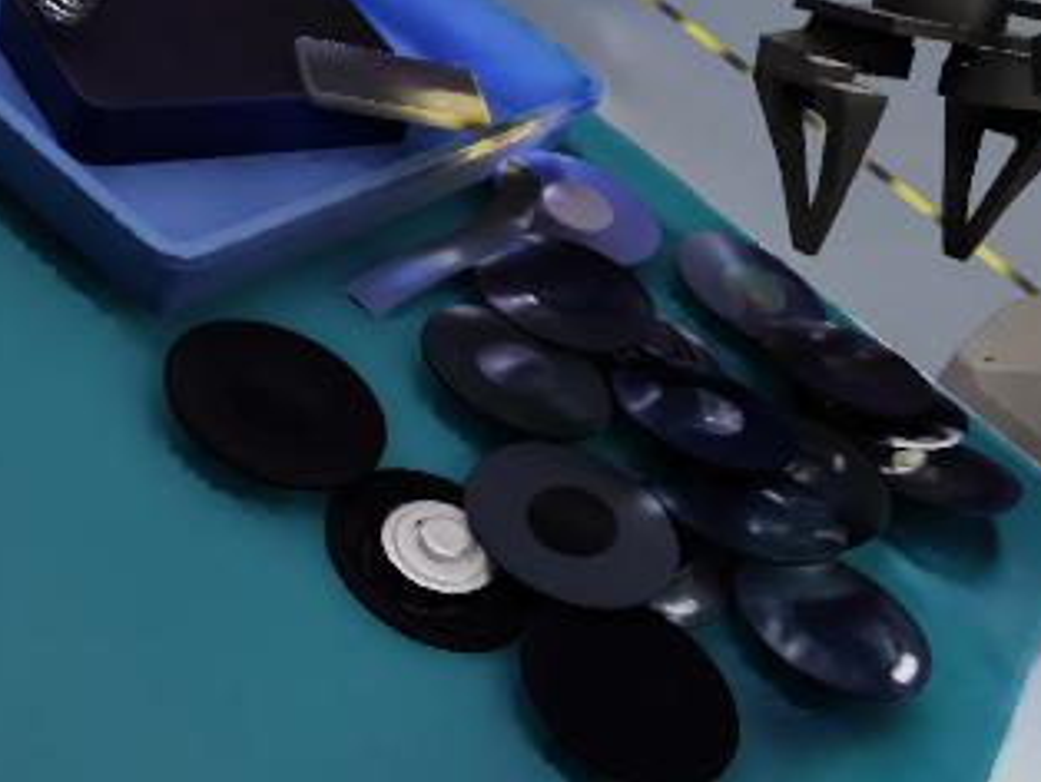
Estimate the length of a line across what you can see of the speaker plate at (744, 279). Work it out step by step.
Physical size ≈ 6.2 cm
Opposite edges: (679, 243), (790, 317)
Apparent size = √((790 − 679)² + (317 − 243)²) = 133 px
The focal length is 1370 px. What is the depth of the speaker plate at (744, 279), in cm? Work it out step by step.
Distance from the camera = focal length × physical size ÷ apparent size = 1370 × 6.2 ÷ 133 = 63.9 cm
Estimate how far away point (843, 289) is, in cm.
202.9
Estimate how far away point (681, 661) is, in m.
0.465
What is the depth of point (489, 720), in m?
0.435
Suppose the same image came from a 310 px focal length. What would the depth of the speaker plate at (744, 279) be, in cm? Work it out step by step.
Distance from the camera = focal length × physical size ÷ apparent size = 310 × 6.2 ÷ 133 = 14.5 cm
